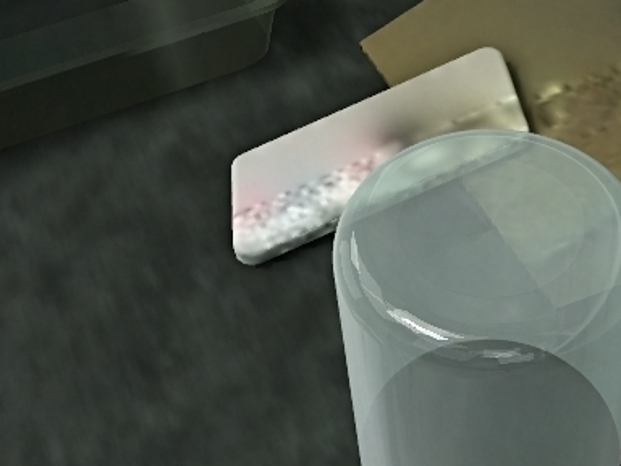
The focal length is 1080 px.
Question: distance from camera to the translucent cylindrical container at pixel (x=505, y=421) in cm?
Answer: 21.5

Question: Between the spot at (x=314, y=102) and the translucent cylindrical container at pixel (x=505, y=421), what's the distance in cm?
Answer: 19.5

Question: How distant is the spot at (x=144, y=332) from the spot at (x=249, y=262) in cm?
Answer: 3.8

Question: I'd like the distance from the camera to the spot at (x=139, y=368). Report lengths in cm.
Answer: 31.8

